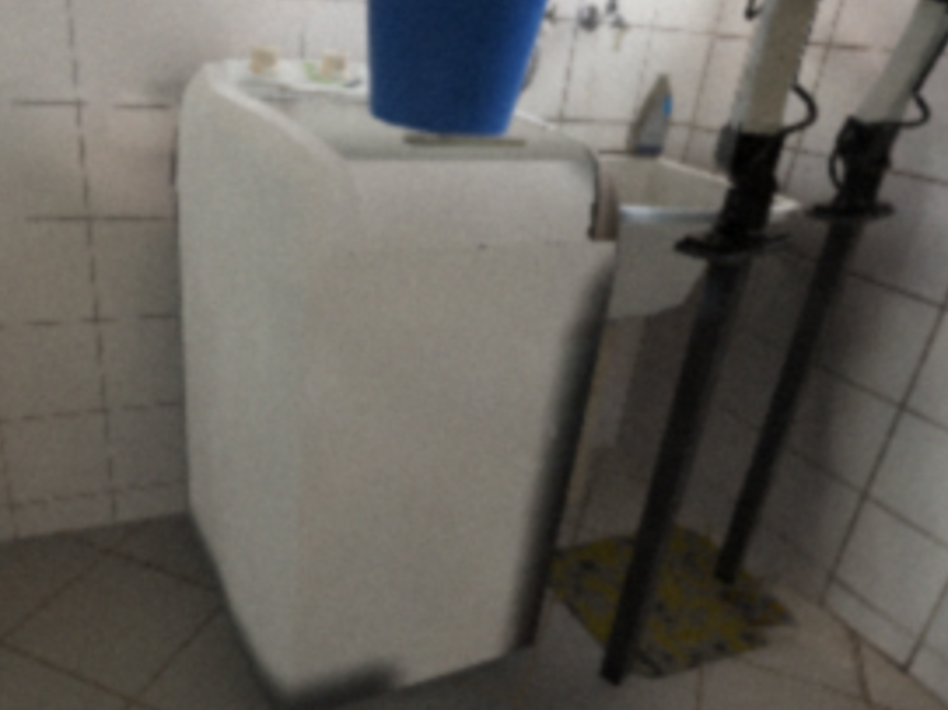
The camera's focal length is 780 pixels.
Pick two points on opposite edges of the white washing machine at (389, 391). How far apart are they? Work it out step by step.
True size ≈ 75.8 cm
Edge pixels: (182, 391), (590, 391)
Apparent size = 590 − 182 = 408 px
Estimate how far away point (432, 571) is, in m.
1.290
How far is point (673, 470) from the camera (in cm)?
125.9
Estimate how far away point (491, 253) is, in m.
1.062
